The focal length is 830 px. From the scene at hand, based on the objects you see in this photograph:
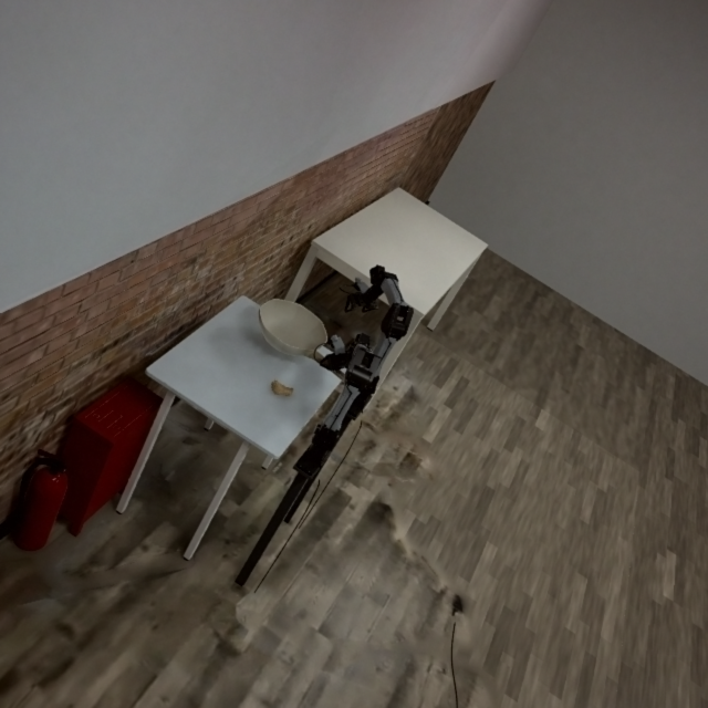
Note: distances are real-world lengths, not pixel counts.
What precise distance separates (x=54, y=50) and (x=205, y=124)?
770 millimetres

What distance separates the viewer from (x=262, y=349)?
348.5 centimetres

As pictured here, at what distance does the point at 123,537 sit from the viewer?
11.080 feet

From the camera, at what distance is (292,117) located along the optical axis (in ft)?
9.426

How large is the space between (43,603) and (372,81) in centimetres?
241.4

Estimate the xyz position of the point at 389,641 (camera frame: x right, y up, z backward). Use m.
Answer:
(0.155, -1.239, -3.576)

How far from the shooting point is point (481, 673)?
12.029 ft

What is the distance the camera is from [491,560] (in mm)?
4281

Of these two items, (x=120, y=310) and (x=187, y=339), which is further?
(x=187, y=339)

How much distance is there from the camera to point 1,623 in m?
2.875

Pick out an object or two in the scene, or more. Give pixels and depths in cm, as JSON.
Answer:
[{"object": "cream pan", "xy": [299, 340], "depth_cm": 352.7}, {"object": "red fire extinguisher", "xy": [39, 491], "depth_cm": 296.0}]

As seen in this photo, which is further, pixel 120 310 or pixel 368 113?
pixel 368 113

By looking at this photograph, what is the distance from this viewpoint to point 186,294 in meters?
3.401

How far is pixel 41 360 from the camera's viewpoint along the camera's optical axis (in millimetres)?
2593

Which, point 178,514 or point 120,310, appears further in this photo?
point 178,514

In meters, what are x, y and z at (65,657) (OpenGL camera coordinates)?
(-1.002, -1.056, -2.883)

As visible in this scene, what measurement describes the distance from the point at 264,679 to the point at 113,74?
2320mm

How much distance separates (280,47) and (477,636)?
2724 mm
